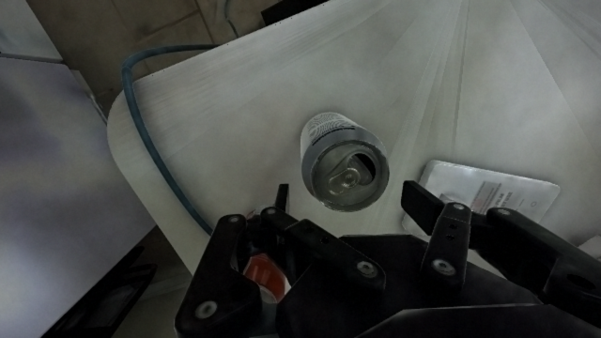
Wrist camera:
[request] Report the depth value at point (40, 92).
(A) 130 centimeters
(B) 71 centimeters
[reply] B
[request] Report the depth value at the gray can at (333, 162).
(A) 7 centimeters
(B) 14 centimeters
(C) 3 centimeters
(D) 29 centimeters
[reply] B
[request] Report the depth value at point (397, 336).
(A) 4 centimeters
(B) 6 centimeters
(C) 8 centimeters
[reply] A
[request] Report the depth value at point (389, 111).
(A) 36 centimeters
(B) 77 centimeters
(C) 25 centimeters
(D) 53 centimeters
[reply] C
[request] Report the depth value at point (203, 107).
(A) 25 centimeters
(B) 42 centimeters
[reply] A
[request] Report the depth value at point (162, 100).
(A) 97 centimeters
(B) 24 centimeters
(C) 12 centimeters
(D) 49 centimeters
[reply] B
